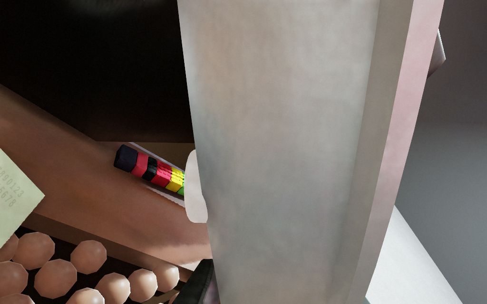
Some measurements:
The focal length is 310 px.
In which direction and by how much should the end effector translate sideways to align with the multicoloured striped block at (125, 163)? Measure in inches. Answer: left by 4.2
Along the gripper's pointing direction, how far is the fingertip plane from the multicoloured striped block at (125, 163)? Measure in inches. Leave out the unit. Answer: 5.2
